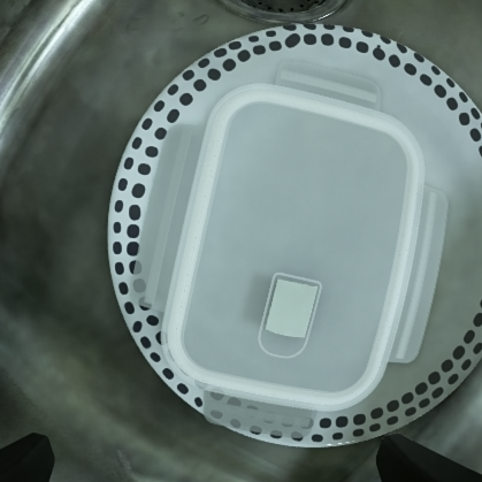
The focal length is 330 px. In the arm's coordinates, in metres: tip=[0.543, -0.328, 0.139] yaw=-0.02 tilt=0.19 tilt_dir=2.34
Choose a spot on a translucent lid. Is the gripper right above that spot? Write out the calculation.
Translucent lid: pixel (270, 318)
Going straight down, the gripper lands at: (242, 341)
Gap right in the picture ≈ 0.015 m
Gap up in the picture ≈ 0.013 m
Picture right, in the arm's axes = (cos(yaw), sin(yaw)) = (cos(-0.02), sin(-0.02)) = (1.000, -0.020)
Picture up, in the arm's axes = (-sin(yaw), cos(yaw)) = (0.020, 1.000)
Move = gap right × picture right + gap up × picture up = 0.015 × (1.000, -0.020) + 0.013 × (0.020, 1.000) = (0.015, 0.013) m
Goal = tip + move = (0.543, -0.328) + (0.015, 0.013) = (0.558, -0.315) m
Distance to move = √(0.015² + 0.013²) = 0.01985 m
Lined up (within 0.02 m)? 0.01985 < 0.02, so yes
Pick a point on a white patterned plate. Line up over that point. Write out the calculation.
White patterned plate: pixel (460, 170)
Going straight down, the gripper lands at: (242, 341)
Gap right in the picture ≈ 0.141 m
Gap up in the picture ≈ 0.099 m
Picture right, in the arm's axes = (cos(yaw), sin(yaw)) = (cos(-0.02), sin(-0.02)) = (1.000, -0.020)
Picture up, in the arm's axes = (-sin(yaw), cos(yaw)) = (0.020, 1.000)
Move = gap right × picture right + gap up × picture up = 0.141 × (1.000, -0.020) + 0.099 × (0.020, 1.000) = (0.143, 0.096) m
Goal = tip + move = (0.543, -0.328) + (0.143, 0.096) = (0.686, -0.232) m
Distance to move = √(0.143² + 0.096²) = 0.172 m
Lined up before moving (within 0.02 m)? 0.172 ≥ 0.02, so no
